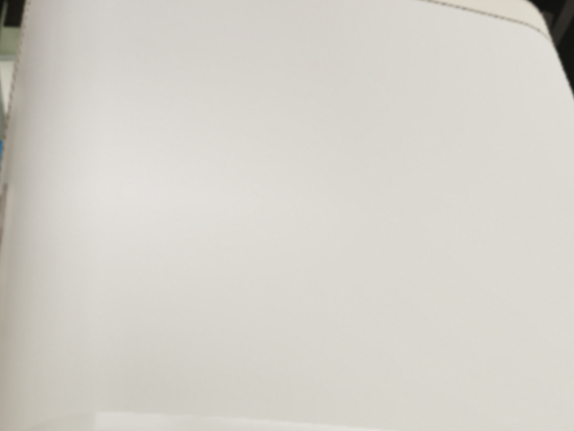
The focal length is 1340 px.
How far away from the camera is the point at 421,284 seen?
1.582 feet

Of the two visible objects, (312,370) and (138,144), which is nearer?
(312,370)

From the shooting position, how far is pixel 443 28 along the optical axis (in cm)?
61.2

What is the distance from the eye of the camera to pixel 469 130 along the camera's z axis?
22.05 inches

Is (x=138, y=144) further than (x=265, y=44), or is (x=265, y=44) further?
(x=265, y=44)

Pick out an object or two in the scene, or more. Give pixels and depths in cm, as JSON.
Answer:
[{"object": "white rounded appliance", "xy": [361, 419], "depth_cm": 42.9}]

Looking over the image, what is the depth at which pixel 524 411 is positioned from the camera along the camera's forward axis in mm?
451

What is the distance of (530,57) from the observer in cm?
62.0

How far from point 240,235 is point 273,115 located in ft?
0.239

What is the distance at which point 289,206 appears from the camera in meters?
0.495

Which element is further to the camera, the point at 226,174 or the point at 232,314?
the point at 226,174

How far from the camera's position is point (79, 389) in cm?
41.5

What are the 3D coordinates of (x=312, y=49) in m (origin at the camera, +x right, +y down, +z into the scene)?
(0.011, -0.071, 0.571)

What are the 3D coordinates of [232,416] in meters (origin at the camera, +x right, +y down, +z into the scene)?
(-0.017, 0.063, 0.417)

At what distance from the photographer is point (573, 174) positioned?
1.845 feet

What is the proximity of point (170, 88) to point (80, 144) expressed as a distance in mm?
50

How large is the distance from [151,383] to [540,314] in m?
0.152

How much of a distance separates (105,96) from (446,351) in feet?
0.548
